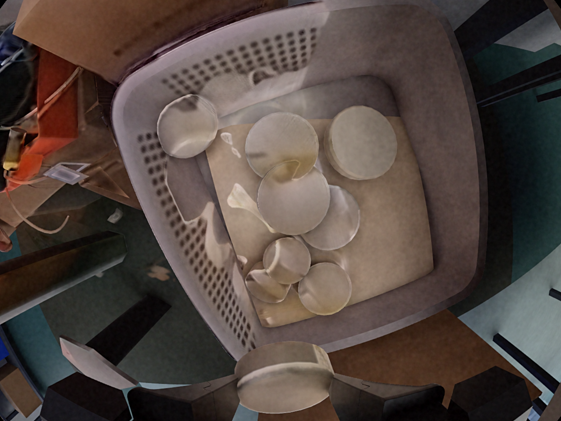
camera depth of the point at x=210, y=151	11 inches.
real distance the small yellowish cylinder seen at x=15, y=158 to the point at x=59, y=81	4 inches.
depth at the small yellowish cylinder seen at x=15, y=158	6 inches.
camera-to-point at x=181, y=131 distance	9 inches.
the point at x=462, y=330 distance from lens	9 inches.
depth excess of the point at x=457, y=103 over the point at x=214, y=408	4 inches.
